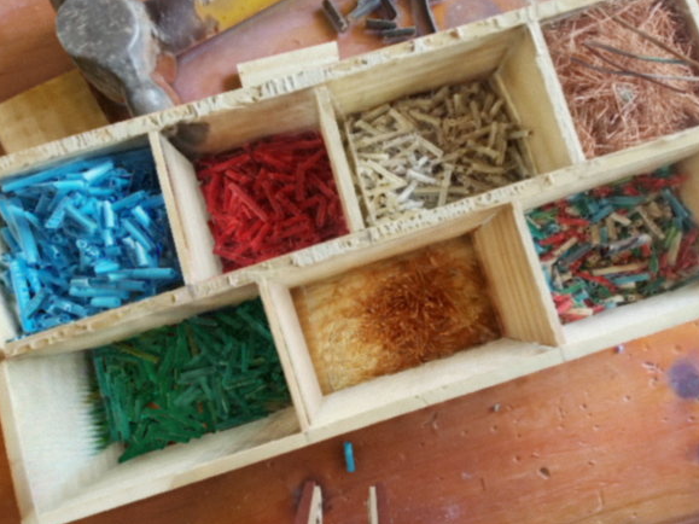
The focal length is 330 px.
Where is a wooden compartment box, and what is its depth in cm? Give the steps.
Position in the image: (76, 434)
Endpoints: (311, 68), (420, 407)
Apparent span = √((420 - 311)² + (407 - 68)²) = 356 px
True span ≈ 14.1 cm
Distance from the camera = focal length · true span / apparent span = 330 · 14.1 / 356 = 13.1 cm
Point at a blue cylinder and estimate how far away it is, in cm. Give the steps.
Position in the image: (27, 236)
Endpoints: (11, 196), (35, 265)
Apparent span = √((35 - 11)² + (265 - 196)²) = 73 px
True span ≈ 2.9 cm
Distance from the camera = focal length · true span / apparent span = 330 · 2.9 / 73 = 13.1 cm
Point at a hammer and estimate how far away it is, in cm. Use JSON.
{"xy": [157, 25], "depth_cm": 17.3}
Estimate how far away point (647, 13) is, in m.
0.137
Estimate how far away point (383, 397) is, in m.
0.130
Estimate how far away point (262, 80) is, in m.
0.194
